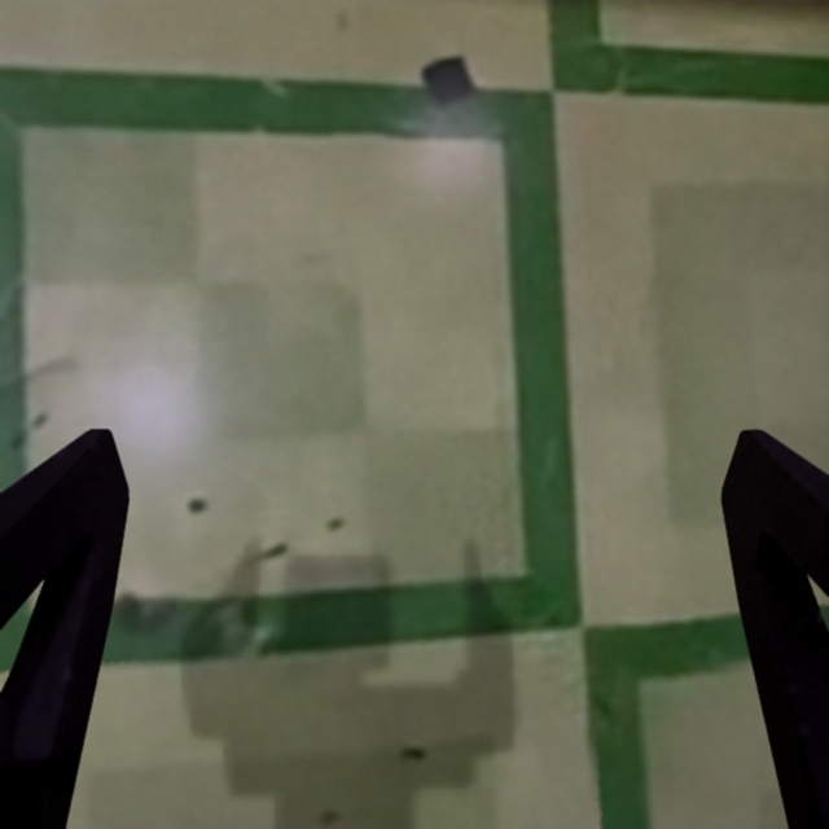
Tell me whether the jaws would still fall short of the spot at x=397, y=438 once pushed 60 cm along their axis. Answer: no
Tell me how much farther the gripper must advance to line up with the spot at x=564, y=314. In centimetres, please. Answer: Along the tool axis, the spot at x=564, y=314 sits beyond the tool tip by 29.7 cm.
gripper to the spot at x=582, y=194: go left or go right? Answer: To line up with the spot at x=582, y=194, the gripper must shift right.
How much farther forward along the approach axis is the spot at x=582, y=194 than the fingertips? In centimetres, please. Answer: The approach-axis offset between the TCP and the spot at x=582, y=194 is 34.6 cm.
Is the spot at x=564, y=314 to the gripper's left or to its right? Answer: From the hand's current position, the spot at x=564, y=314 is to the right.
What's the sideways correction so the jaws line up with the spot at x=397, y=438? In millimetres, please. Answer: The off-center distance of the spot at x=397, y=438 from the gripper centerline is 10 mm to the left.
